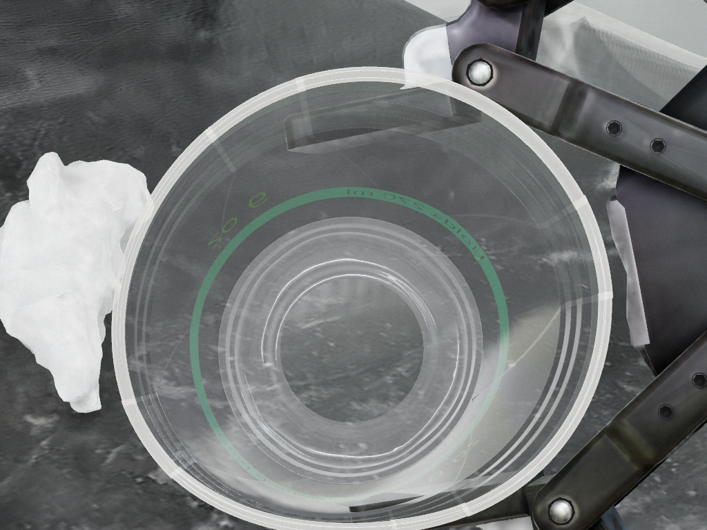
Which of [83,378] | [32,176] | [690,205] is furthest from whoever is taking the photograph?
[32,176]

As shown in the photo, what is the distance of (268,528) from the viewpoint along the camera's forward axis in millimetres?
556

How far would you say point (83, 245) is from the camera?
0.604 m

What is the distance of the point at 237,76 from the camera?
85.1 cm

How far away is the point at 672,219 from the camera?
37.0 centimetres

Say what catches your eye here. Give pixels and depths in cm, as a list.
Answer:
- clear plastic cup (374,343): 43.9 cm

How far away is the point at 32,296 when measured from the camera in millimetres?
594

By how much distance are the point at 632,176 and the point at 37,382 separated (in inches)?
11.63

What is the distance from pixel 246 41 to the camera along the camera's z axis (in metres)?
0.888

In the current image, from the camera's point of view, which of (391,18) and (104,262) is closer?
(104,262)

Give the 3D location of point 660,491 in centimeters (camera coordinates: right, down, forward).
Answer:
(9.4, 7.0, 58.7)

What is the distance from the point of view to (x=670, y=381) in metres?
0.363

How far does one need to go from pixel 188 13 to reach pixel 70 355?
0.368 m

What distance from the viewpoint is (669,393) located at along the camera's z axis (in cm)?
36.3

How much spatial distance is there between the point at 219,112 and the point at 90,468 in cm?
27.1

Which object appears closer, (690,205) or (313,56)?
(690,205)

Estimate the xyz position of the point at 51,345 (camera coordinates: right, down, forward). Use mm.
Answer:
(-91, 24, 577)

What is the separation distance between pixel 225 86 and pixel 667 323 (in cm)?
49.2
